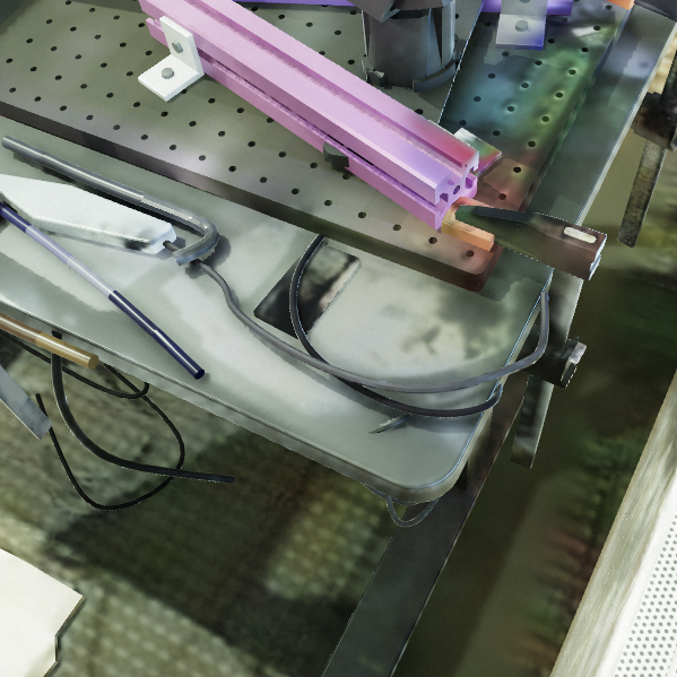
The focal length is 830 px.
- Euclidean the black cord at pixel (445, 415)–the spot at (508, 302): 9cm
- deeper of the black cord at pixel (445, 415) and the spot at (613, 305): the spot at (613, 305)
- dist the spot at (612, 278) to the spot at (346, 502): 59cm
- line length the spot at (341, 213) to the spot at (312, 520): 77cm
- range to the spot at (312, 520): 123cm
- Distance (the spot at (103, 546), the spot at (613, 305)): 89cm
- depth of the spot at (103, 546): 124cm
- larger camera distance the spot at (346, 502) or the spot at (341, 213): the spot at (346, 502)
